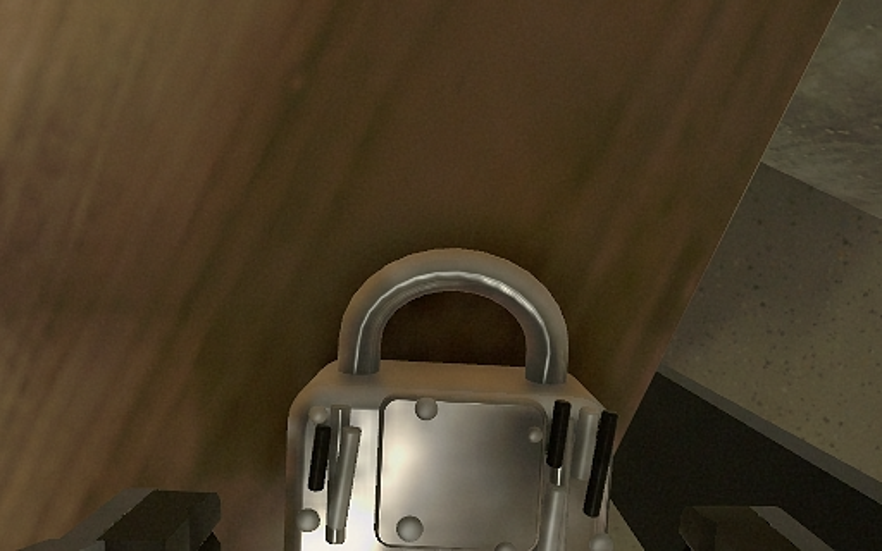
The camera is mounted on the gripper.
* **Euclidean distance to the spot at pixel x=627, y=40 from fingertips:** 9 centimetres
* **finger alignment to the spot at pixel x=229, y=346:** left 4 centimetres; up 3 centimetres
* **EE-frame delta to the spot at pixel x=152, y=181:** left 6 centimetres; up 6 centimetres; forward 1 centimetre
